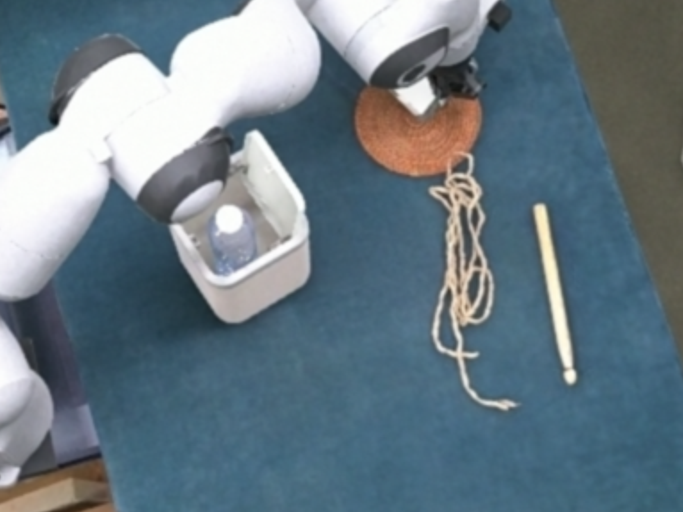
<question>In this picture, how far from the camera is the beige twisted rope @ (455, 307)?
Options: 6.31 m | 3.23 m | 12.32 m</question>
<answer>3.23 m</answer>
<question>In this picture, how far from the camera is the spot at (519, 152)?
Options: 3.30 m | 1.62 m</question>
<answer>3.30 m</answer>
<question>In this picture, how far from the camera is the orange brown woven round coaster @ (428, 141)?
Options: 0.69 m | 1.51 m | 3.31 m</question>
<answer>3.31 m</answer>
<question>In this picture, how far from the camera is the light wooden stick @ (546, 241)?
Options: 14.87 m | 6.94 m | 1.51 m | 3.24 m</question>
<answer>3.24 m</answer>
